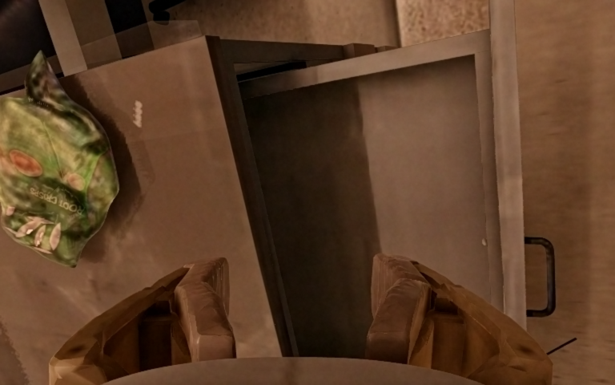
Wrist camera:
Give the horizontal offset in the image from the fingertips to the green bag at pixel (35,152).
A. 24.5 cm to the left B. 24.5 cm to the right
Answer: A.
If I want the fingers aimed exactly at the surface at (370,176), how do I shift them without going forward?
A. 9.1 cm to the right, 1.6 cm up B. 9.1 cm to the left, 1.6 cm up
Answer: A.
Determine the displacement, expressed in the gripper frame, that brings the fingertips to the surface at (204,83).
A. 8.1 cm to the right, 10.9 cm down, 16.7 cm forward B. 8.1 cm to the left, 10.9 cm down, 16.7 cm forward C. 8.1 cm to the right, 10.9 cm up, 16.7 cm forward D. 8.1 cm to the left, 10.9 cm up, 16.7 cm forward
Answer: D.
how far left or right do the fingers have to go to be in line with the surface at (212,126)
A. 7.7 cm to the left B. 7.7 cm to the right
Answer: A.
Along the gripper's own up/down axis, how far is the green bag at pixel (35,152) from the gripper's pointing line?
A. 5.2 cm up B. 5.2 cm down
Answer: A.
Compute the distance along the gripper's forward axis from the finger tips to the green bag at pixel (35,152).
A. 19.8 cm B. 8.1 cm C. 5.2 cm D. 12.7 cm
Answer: A.
